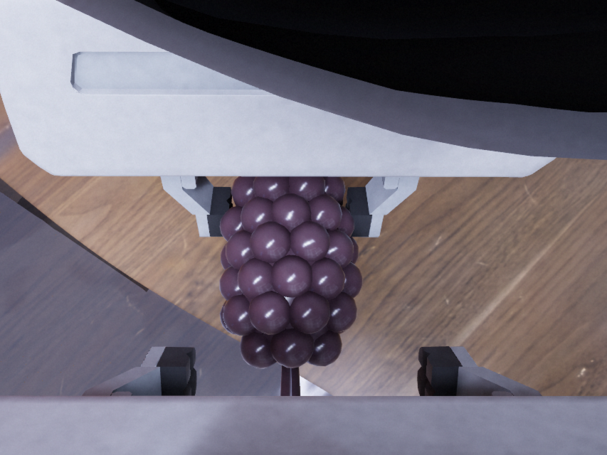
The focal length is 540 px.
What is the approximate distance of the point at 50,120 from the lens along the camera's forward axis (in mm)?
185

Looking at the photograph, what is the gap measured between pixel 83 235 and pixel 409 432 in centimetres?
34.6

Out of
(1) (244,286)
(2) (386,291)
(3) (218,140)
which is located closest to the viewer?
(3) (218,140)

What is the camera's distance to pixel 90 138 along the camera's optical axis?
19.1 cm

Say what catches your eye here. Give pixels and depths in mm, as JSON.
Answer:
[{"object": "toy grapes", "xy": [284, 296], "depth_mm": 213}]

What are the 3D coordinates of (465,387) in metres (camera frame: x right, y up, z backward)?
(0.050, -0.050, -0.169)

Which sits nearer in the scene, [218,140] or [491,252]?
[218,140]

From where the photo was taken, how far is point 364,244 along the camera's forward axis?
0.413 m

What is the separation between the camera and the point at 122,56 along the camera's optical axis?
170 mm

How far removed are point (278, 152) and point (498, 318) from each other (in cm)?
27.0

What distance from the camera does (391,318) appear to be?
1.305ft

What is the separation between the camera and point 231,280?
22.3cm

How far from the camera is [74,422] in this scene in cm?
12.3

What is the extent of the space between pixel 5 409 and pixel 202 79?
112mm

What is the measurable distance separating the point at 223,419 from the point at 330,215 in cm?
11.2

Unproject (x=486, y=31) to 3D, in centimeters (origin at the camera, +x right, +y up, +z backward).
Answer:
(0.7, 0.8, -2.1)

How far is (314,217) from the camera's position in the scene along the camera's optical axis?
0.222 m

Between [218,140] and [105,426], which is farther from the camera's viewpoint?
[218,140]
